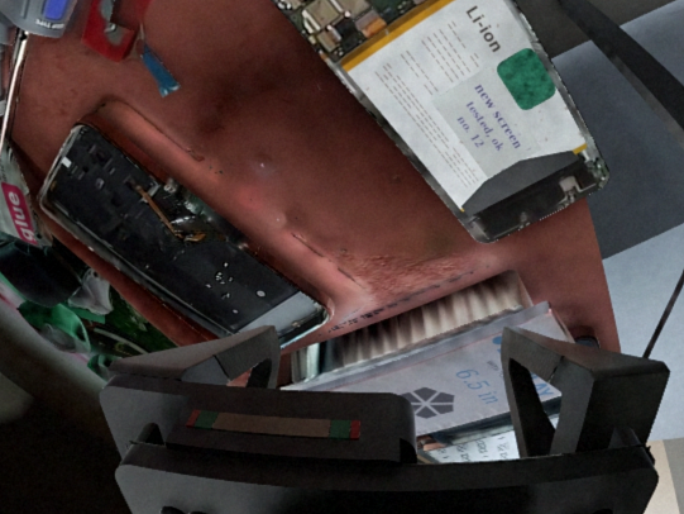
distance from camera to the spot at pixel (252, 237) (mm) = 255
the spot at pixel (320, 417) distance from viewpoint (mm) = 89
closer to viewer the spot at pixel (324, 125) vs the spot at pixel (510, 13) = spot at pixel (510, 13)
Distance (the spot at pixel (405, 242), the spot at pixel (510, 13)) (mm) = 126
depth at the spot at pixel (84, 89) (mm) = 203
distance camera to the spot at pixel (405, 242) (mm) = 242
